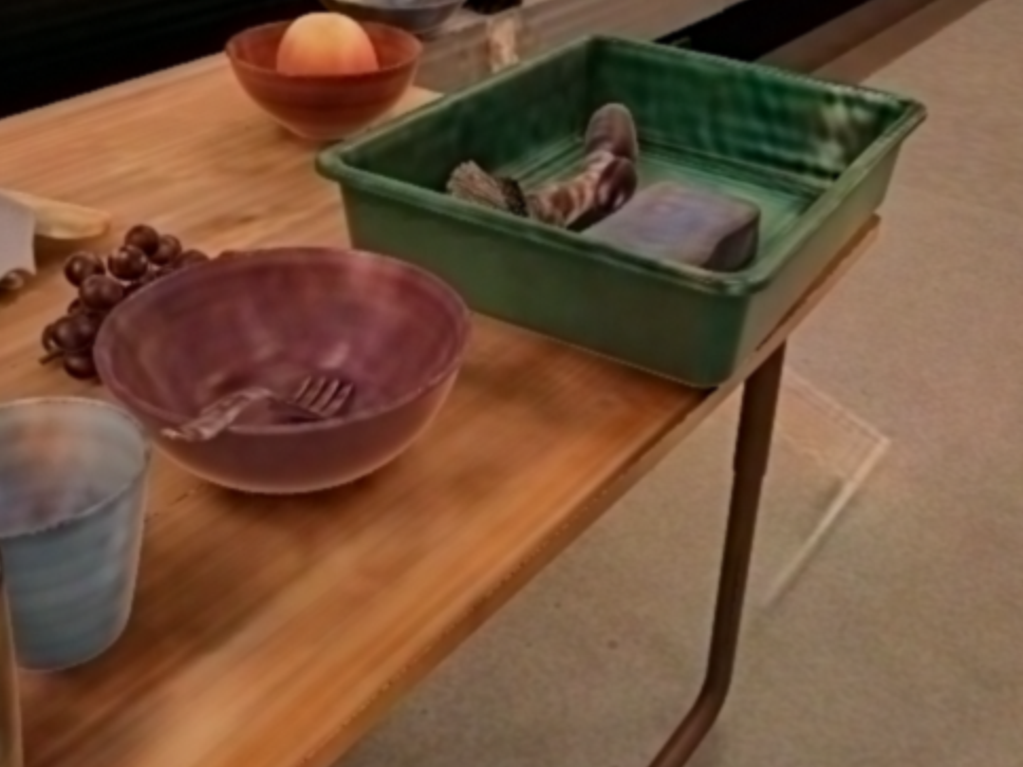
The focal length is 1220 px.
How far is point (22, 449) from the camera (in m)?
0.46
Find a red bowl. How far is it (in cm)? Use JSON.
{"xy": [368, 91], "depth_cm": 85.9}
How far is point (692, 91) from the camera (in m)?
0.89
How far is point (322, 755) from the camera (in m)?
0.42
